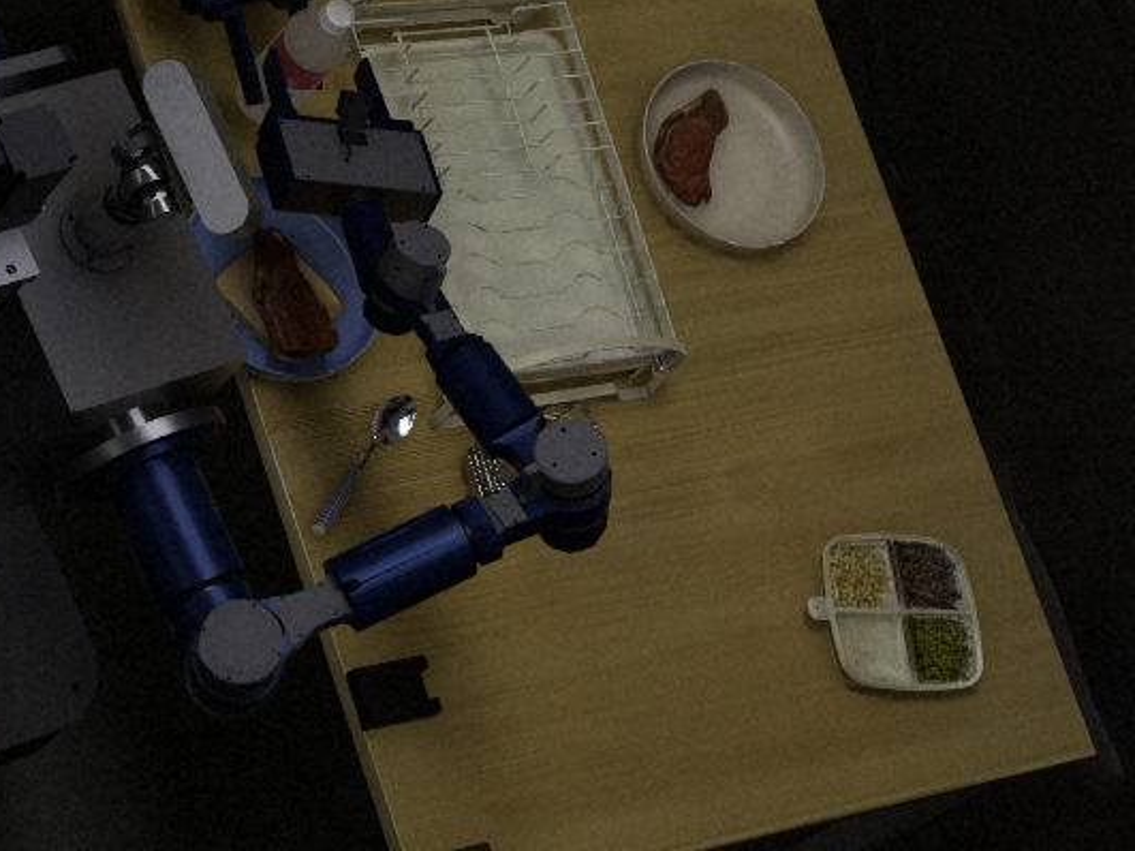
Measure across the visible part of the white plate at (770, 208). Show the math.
Actual size: about 21.1 cm
Opposite edges: (658, 85), (803, 230)
Apparent size = sqrt((803 - 658)^2 + (230 - 85)^2) = 205 px
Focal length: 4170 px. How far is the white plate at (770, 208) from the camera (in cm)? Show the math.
Depth = focal length * actual size / apparent size = 4170 * 21.1 / 205 = 429.2 cm
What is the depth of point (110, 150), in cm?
355.5
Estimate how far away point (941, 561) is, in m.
4.213
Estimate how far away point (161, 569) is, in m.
3.501
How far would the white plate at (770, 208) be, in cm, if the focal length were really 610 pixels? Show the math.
Depth = focal length * actual size / apparent size = 610 * 21.1 / 205 = 62.8 cm
